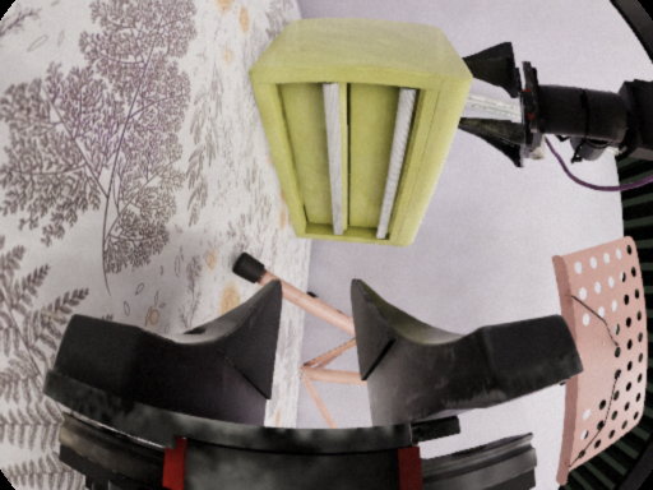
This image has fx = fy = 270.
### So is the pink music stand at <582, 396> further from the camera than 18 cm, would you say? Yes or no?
Yes.

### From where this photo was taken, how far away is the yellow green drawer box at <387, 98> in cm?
21.6

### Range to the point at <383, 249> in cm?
56.2

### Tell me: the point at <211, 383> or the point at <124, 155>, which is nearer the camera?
point at <211, 383>

